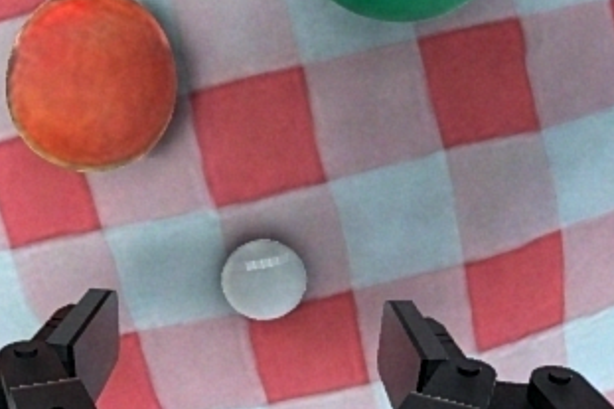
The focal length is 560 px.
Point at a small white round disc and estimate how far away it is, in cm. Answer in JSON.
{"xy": [269, 281], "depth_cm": 18.5}
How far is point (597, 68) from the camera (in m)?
0.18
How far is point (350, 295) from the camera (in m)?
0.19
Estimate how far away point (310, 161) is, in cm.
18.7
